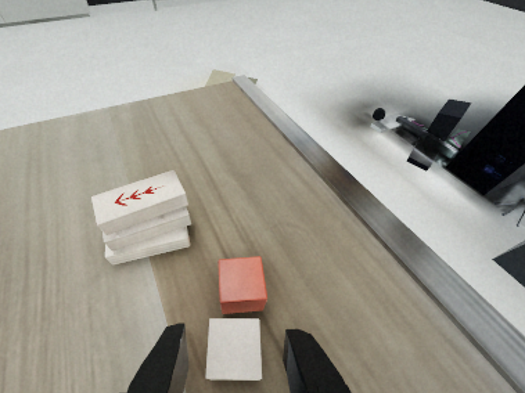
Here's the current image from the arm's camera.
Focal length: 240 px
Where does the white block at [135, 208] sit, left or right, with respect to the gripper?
left
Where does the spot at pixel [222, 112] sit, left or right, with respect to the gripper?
left
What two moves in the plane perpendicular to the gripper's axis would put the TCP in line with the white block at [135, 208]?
6.9 centimeters to the left, 6.1 centimeters up
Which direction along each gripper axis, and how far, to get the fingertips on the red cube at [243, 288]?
0.4 centimeters to the right, 1.8 centimeters up, 2.3 centimeters forward
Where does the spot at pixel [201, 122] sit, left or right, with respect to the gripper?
left
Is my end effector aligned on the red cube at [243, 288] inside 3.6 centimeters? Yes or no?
yes
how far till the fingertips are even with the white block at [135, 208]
5.2 centimeters
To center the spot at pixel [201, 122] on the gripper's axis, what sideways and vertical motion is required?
4.3 centimeters to the left, 13.2 centimeters up
